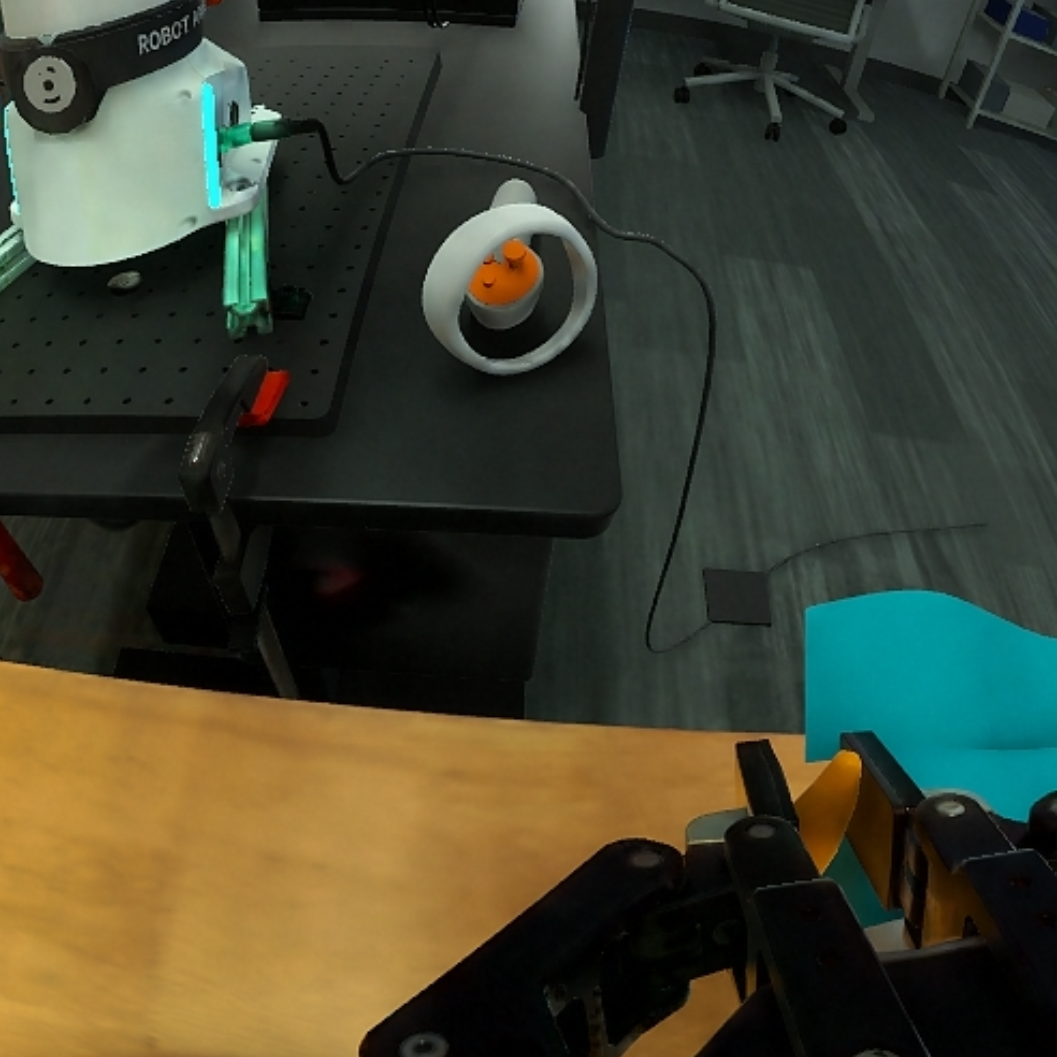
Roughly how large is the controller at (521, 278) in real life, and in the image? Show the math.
Real size: about 9.2 cm
Edges: (449, 351), (573, 226)
Apparent size = sqrt((573 - 449)^2 + (351 - 226)^2) = 176 px
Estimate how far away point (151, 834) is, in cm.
25.6
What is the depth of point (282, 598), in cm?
48.6
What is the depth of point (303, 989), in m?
0.237
